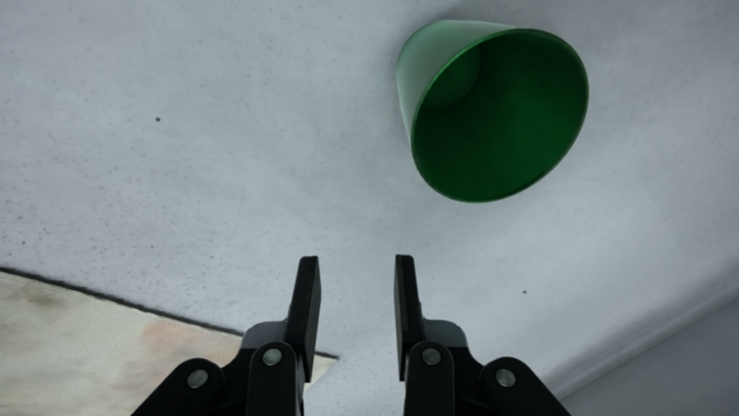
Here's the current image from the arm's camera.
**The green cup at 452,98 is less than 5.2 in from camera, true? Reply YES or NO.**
NO

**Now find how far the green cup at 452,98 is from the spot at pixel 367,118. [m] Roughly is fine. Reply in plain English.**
From the spot at pixel 367,118 to the green cup at 452,98 it is 0.05 m.

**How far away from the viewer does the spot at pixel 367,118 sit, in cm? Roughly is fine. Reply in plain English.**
The spot at pixel 367,118 lies at roughly 25 cm from the camera.

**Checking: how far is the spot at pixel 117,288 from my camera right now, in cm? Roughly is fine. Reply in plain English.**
Measured from the camera, the spot at pixel 117,288 is 29 cm away.

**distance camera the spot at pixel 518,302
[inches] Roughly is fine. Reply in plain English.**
Along the camera's viewing axis, the spot at pixel 518,302 is 15 in out.

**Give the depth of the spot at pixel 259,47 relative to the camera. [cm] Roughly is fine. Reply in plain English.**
The spot at pixel 259,47 sits 22 cm from the camera.

